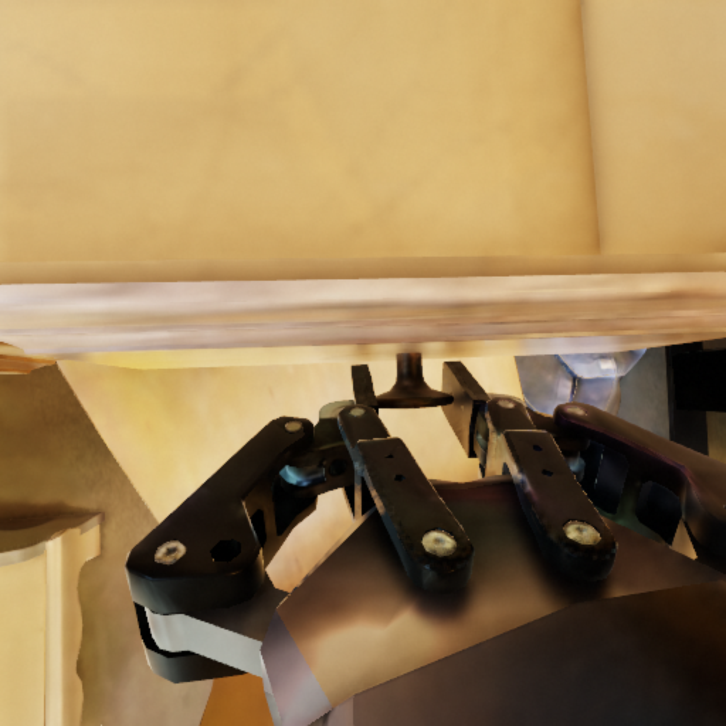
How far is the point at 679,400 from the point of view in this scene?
0.818 metres

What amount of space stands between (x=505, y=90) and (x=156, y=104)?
16.4 centimetres

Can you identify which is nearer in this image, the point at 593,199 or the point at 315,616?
the point at 315,616

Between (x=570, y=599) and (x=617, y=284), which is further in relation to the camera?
(x=617, y=284)

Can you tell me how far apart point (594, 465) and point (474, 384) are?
0.143ft

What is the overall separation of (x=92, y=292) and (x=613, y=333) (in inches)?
5.49

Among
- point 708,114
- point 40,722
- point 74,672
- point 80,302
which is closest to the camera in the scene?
point 80,302

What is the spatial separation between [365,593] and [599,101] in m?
0.240

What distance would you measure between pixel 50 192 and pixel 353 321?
6.54 inches

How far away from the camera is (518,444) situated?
10.2 cm

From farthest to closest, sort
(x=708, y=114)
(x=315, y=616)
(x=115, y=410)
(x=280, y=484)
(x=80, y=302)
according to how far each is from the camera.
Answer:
(x=115, y=410) → (x=708, y=114) → (x=280, y=484) → (x=80, y=302) → (x=315, y=616)

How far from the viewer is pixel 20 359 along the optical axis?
17.1 centimetres

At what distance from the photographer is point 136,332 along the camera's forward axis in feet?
0.366

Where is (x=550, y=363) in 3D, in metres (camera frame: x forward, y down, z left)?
(0.680, 0.001, -0.295)

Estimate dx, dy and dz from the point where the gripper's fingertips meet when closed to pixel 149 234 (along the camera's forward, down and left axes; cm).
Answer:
(1.8, -6.7, 11.1)

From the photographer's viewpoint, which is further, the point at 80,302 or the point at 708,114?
the point at 708,114

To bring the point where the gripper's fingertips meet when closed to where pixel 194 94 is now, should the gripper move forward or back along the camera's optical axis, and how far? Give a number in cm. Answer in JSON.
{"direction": "forward", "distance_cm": 2.3}

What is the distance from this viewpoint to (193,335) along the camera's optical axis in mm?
115

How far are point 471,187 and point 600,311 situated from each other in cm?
11.2

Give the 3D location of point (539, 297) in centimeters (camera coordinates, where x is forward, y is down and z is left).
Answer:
(10.8, -1.6, -4.4)

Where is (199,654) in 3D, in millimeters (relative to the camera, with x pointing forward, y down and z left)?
(79, 53, 30)

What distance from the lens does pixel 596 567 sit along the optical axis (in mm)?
71

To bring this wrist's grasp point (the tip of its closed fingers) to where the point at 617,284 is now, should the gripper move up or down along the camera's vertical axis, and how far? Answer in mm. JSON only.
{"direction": "up", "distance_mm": 29}

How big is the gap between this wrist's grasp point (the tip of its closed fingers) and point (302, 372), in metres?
0.258

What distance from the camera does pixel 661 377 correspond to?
904 millimetres

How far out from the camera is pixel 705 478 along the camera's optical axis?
0.314ft

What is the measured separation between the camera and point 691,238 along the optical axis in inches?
6.29
